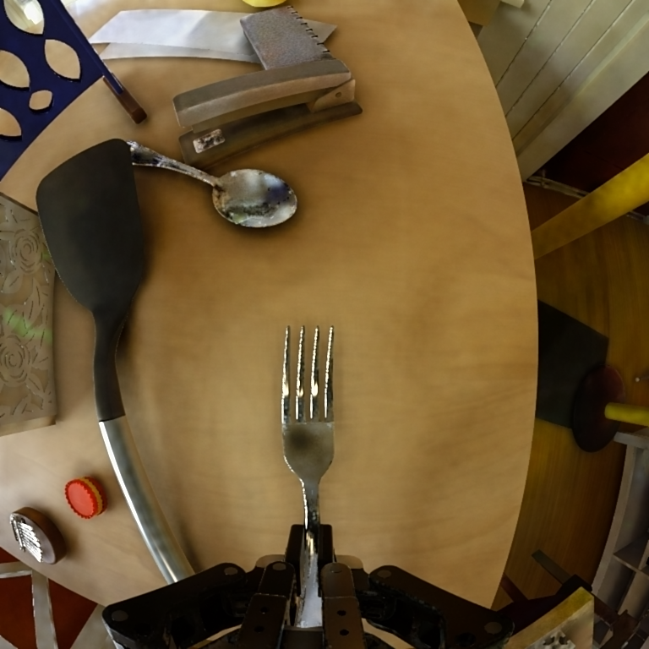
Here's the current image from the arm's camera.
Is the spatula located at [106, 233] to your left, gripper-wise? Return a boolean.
True

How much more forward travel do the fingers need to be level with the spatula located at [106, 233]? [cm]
1.3 centimetres

